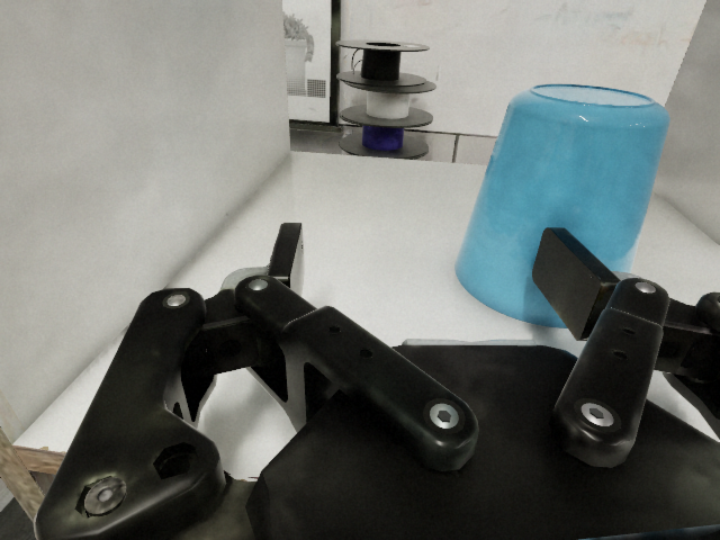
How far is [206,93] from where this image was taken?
21.4 centimetres

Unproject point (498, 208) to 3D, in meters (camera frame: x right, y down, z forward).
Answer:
(0.057, -0.025, 0.174)

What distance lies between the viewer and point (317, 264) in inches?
8.45

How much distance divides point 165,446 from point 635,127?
163mm

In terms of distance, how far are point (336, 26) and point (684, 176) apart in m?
0.97

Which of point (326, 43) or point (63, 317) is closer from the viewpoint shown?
point (63, 317)

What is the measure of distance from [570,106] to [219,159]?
17.5cm

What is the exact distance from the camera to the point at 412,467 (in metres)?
0.07

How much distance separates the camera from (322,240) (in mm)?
237

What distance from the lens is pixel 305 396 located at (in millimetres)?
92

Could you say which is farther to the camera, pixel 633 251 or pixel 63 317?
pixel 633 251

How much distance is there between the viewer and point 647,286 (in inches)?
4.30

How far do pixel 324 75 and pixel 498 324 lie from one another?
107.7 cm

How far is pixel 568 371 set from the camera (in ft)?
0.28

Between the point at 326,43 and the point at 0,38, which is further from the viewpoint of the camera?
the point at 326,43

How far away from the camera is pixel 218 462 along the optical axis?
0.07 metres

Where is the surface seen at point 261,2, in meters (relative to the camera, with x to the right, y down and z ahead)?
(-0.063, -0.171, 0.274)
